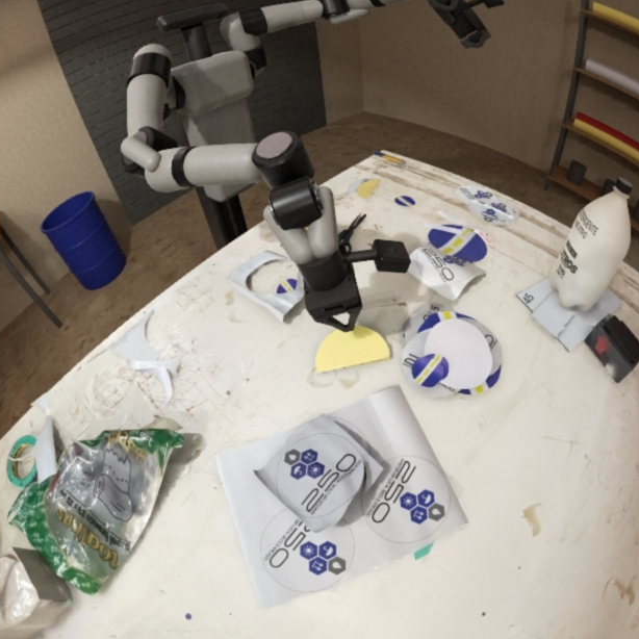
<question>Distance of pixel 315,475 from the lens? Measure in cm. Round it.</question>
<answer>39 centimetres</answer>
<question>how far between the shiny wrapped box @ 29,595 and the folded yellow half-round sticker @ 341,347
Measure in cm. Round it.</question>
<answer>63 centimetres</answer>
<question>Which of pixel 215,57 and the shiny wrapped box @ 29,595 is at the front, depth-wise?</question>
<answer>the shiny wrapped box @ 29,595</answer>
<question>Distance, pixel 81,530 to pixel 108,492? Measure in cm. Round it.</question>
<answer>8 centimetres</answer>
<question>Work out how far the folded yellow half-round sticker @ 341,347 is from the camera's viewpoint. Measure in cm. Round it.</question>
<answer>54 centimetres</answer>
